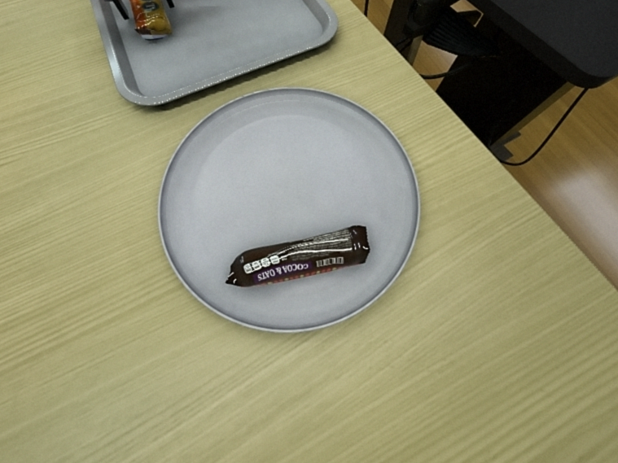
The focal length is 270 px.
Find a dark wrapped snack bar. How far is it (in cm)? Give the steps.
Pixel: (341, 253)
Edge pixels: (228, 274), (368, 242)
Size in pixels = √((368 − 228)² + (274 − 242)²) = 144 px
True size ≈ 13.1 cm
Distance = focal length × true size ÷ size in pixels = 270 × 13.1 ÷ 144 = 24.6 cm
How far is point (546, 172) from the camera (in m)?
1.08
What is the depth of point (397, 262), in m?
0.25
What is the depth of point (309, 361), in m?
0.23
